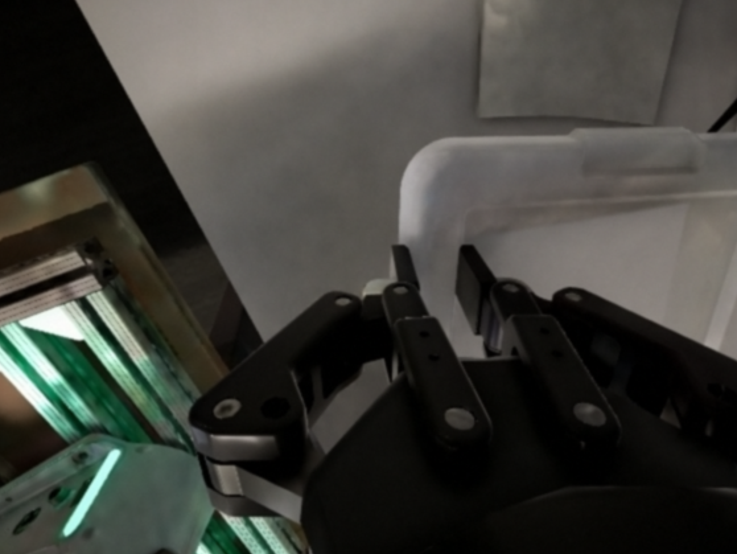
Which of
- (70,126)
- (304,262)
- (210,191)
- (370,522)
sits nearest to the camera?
(370,522)

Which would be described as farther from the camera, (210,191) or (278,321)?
(278,321)

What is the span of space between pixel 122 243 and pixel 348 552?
0.39 m

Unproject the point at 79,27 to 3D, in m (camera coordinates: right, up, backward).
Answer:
(-0.735, 0.639, -1.049)

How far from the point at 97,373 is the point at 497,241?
42.2cm

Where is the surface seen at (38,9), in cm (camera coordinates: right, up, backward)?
(-81.7, 66.5, -102.4)

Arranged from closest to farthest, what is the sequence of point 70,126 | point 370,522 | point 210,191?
point 370,522 < point 210,191 < point 70,126

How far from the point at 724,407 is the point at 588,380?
0.03 m

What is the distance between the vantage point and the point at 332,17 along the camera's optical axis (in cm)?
21.8

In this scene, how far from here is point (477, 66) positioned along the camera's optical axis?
0.24m

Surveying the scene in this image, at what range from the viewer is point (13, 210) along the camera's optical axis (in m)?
0.35

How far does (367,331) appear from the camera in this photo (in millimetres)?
122

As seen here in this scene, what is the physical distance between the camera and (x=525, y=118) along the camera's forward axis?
255mm

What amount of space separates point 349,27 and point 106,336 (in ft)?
1.09

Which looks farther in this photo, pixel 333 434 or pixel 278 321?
pixel 333 434

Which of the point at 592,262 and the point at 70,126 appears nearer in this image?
the point at 592,262

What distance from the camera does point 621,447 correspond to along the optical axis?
0.252ft

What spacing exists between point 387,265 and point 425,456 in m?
0.21

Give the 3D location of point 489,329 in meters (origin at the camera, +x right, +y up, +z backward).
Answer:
(0.041, -0.018, -0.134)

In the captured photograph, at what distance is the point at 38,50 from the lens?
3.468ft

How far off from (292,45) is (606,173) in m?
0.17

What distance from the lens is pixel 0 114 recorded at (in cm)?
110.1

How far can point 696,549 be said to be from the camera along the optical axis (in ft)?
0.12
